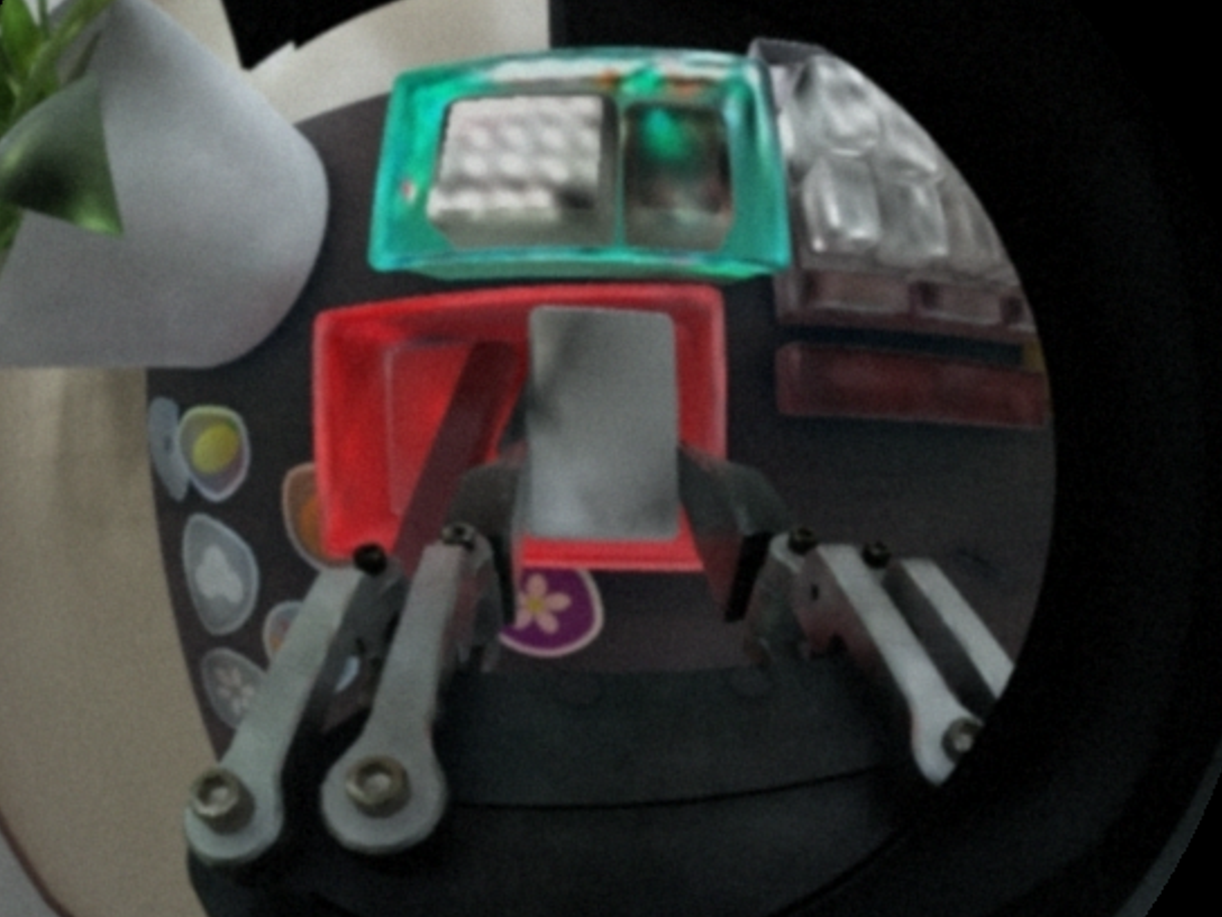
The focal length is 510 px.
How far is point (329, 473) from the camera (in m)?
0.18
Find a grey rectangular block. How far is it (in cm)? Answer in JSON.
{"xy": [627, 396], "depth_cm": 13.1}
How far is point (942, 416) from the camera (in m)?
0.16
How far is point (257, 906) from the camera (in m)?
0.01
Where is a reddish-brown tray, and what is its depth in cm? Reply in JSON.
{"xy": [845, 306], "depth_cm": 15.0}
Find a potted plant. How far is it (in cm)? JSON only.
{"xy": [165, 183], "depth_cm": 10.9}
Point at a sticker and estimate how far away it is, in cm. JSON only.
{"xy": [223, 605], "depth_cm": 26.1}
